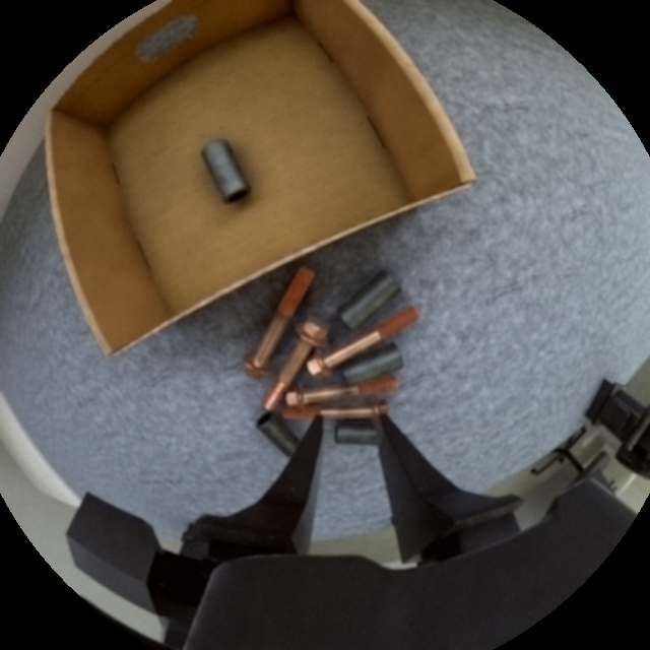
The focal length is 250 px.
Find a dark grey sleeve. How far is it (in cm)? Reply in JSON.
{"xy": [350, 368], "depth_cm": 14.9}
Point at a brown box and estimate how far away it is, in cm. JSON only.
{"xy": [161, 248], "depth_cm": 13.6}
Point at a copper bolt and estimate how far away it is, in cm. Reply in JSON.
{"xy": [317, 326], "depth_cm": 13.8}
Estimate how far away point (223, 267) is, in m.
0.142
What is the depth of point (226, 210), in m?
0.130
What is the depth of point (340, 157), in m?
0.121
